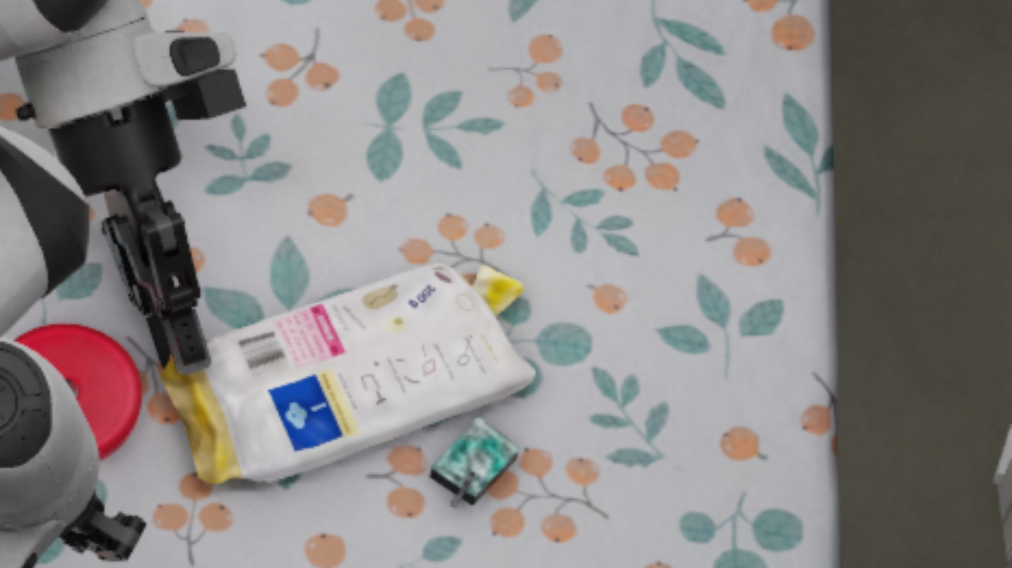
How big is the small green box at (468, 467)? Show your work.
Physical span ≈ 4.9 cm
Edges: (447, 489), (502, 434)
Span in pixels = √((502 - 447)² + (489 - 434)²) = 78 px
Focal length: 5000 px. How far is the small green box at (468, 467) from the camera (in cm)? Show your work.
Distance = focal length · physical span / span in pixels = 5000 · 4.9 / 78 = 314.1 cm
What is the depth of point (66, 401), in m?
2.715
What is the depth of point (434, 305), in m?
3.176
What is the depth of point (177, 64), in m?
3.114
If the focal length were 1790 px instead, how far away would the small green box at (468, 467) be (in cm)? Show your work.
Distance = focal length · physical span / span in pixels = 1790 · 4.9 / 78 = 112.4 cm
